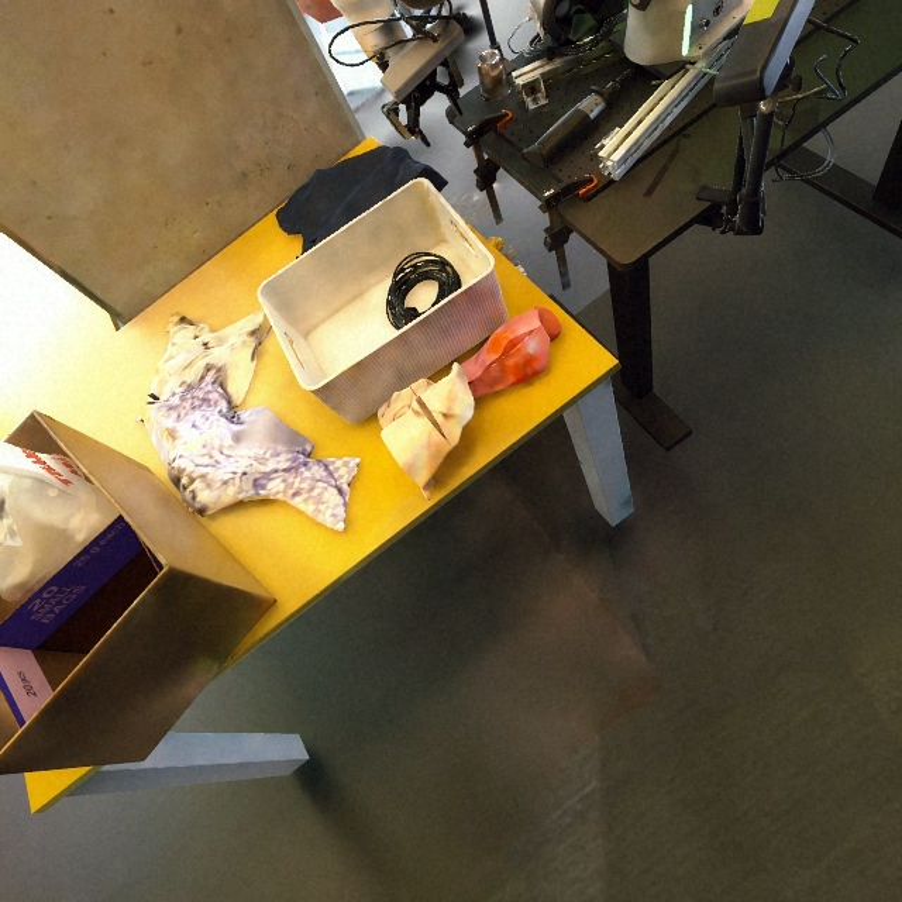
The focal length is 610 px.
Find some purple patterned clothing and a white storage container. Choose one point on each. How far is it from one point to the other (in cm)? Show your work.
Purple patterned clothing: at (230, 444), depth ≈ 115.7 cm
White storage container: at (351, 330), depth ≈ 123.9 cm
Gap across the image ≈ 31.8 cm
Depth gap = 123.9 − 115.7 = 8.2 cm
Total distance = √(gap across the image² + depth gap²) = √(31.8² + 8.2²) = 32.8 cm
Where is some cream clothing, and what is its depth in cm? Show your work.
Pixel: (413, 426)
Opposite edges: (393, 458), (473, 408)
Apparent size = √((473 − 393)² + (458 − 408)²) = 94 px
True size ≈ 15.2 cm
Depth = focal length × true size ÷ apparent size = 610 × 15.2 ÷ 94 = 98.6 cm
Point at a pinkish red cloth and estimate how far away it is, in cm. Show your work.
Pixel: (532, 333)
Opposite edges: (500, 327), (527, 380)
Apparent size = √((527 − 500)² + (380 − 327)²) = 59 px
True size ≈ 10.3 cm
Depth = focal length × true size ÷ apparent size = 610 × 10.3 ÷ 59 = 106.5 cm
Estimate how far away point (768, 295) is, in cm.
186.1
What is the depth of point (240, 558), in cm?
110.6
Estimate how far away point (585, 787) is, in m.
1.48
